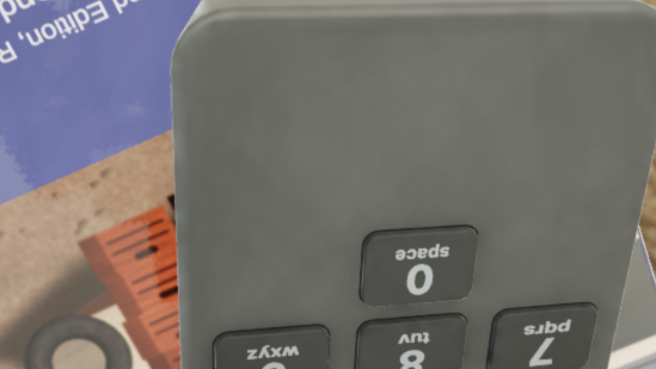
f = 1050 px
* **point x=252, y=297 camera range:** 4 inches
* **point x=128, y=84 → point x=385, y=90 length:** 4 inches
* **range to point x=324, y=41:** 3 inches
